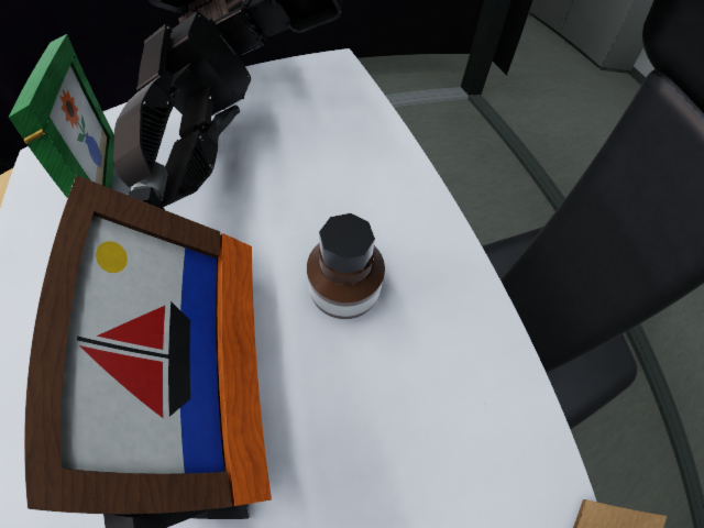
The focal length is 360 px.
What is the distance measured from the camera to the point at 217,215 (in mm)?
292

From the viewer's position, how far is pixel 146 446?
0.13 m

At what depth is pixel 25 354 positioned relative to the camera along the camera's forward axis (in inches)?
8.53

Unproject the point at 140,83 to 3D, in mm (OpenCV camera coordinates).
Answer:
(-146, -125, 197)

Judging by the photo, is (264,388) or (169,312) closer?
(169,312)

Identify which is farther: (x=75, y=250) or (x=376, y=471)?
(x=376, y=471)

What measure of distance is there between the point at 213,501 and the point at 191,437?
0.107 ft

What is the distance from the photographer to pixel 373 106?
14.65 inches

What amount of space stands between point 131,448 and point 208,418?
4.4 cm

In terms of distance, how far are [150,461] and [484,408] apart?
20.5cm

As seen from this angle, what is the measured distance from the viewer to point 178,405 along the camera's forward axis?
149mm

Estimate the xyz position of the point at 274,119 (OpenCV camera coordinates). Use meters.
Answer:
(-0.082, -0.154, 0.356)

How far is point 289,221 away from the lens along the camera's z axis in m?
0.29

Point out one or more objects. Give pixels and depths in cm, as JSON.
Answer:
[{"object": "wooden strip", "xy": [237, 347], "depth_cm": 18.9}, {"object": "stopper", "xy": [341, 235], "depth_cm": 20.4}, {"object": "round container", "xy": [332, 294], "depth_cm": 22.5}]

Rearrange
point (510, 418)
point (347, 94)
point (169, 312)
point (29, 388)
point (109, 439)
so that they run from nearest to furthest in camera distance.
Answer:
1. point (29, 388)
2. point (109, 439)
3. point (169, 312)
4. point (510, 418)
5. point (347, 94)

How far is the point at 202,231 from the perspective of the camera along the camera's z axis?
7.98 inches

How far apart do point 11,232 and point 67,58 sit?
205 mm

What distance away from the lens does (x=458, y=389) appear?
22.9 cm
